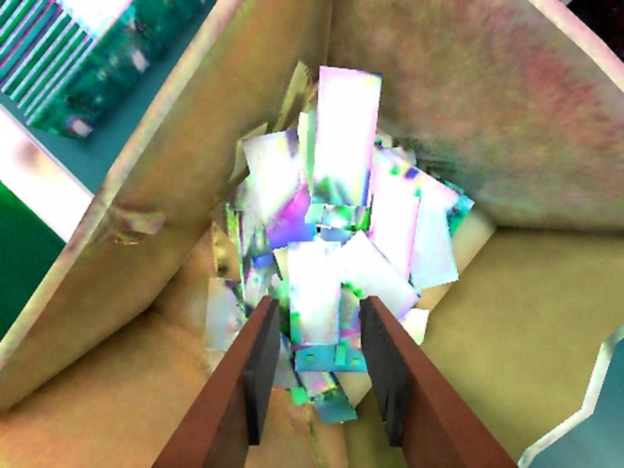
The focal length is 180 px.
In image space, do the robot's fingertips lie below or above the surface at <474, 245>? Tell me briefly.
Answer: In the image, the robot's fingertips are below the surface at <474, 245>.
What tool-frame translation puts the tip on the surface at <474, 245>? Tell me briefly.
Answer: Should be 115mm to the right, 23mm up and 54mm forward.
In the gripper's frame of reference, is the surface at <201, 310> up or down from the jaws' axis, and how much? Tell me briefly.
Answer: Move 26mm down.
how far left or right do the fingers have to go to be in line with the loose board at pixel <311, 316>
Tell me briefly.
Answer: 4mm to the left or so.
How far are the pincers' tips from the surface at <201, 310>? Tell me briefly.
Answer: I'd put it at 102mm.
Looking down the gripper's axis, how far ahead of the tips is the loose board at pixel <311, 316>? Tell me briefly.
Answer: Roughly 13mm ahead of the tips.
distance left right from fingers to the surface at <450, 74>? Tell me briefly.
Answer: Best guess: 52mm to the right.
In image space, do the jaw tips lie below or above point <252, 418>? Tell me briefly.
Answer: The jaw tips appear above point <252, 418> in the image.
